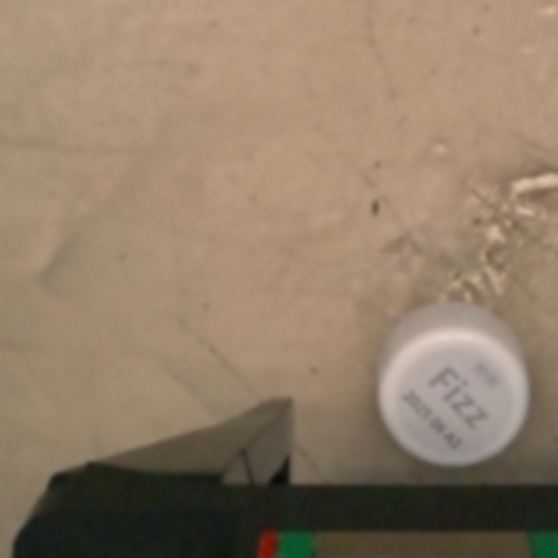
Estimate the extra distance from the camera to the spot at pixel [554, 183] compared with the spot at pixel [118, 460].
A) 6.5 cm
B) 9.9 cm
A
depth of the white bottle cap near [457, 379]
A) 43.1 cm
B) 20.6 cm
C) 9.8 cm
B
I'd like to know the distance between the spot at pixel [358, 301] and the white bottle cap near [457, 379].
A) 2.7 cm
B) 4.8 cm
A
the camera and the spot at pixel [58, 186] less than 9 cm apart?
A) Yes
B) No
B
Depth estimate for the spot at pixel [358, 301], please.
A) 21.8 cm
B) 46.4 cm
A
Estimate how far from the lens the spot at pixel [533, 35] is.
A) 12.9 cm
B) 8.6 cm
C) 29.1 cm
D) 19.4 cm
D
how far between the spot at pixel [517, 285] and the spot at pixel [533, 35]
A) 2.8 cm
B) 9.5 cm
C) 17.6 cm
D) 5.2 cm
D
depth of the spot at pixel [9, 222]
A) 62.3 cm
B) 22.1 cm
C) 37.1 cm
B
